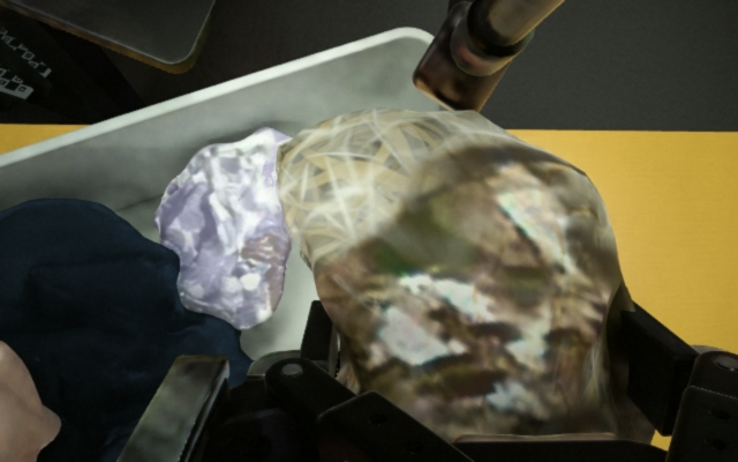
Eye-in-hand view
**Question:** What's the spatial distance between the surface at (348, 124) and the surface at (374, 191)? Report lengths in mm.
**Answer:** approximately 23 millimeters

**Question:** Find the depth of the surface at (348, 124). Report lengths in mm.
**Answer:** approximately 146 millimeters

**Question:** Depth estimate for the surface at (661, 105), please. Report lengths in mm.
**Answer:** approximately 1386 millimeters

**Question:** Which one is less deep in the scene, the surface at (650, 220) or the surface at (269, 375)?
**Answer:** the surface at (269, 375)

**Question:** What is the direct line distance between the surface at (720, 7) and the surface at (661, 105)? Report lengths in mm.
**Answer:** approximately 350 millimeters

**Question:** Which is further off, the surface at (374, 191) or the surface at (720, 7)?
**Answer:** the surface at (720, 7)

